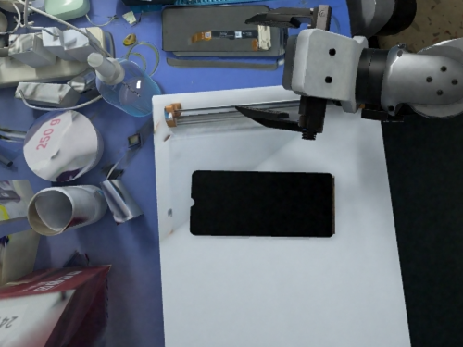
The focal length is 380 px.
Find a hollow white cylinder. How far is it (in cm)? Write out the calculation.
Position in the image: (47, 204)
Edges: (59, 187), (73, 229)
Apparent span = sqrt((73 - 59)^2 + (229 - 187)^2) = 44 px
Actual span: about 5.2 cm
Distance = focal length * actual span / apparent span = 380 * 5.2 / 44 = 44.9 cm
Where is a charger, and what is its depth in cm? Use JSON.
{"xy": [17, 45], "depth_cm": 46.2}
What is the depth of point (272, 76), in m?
0.549
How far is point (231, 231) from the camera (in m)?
0.421
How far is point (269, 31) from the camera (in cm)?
54.5
